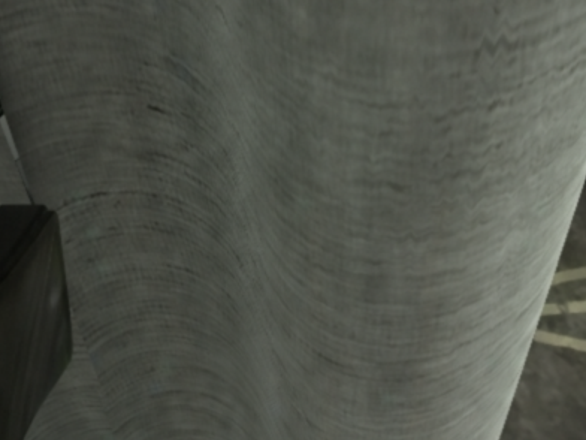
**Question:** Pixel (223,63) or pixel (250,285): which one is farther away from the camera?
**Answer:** pixel (250,285)

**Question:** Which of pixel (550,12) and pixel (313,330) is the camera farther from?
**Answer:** pixel (313,330)

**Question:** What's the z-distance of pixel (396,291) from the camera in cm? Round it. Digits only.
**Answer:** 18

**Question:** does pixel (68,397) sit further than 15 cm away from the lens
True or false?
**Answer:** True

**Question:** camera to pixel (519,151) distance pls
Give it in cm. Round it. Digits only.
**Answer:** 16

